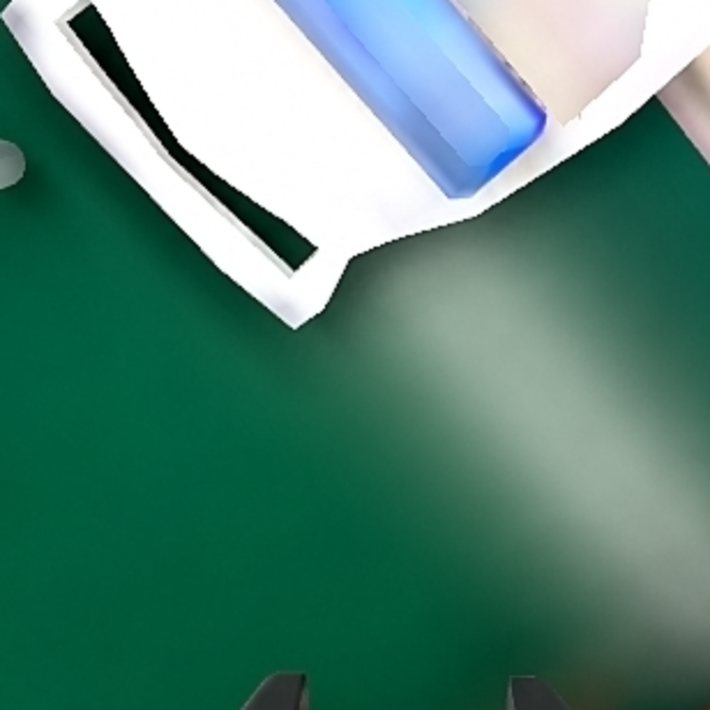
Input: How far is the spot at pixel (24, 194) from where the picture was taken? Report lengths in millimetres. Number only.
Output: 155
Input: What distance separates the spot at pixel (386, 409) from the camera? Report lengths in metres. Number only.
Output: 0.159
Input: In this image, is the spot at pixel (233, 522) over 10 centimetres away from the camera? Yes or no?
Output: Yes
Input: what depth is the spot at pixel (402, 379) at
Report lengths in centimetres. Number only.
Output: 15.8
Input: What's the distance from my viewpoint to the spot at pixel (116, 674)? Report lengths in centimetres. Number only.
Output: 16.8
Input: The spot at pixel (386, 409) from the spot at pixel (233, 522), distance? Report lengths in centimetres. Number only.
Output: 2.3
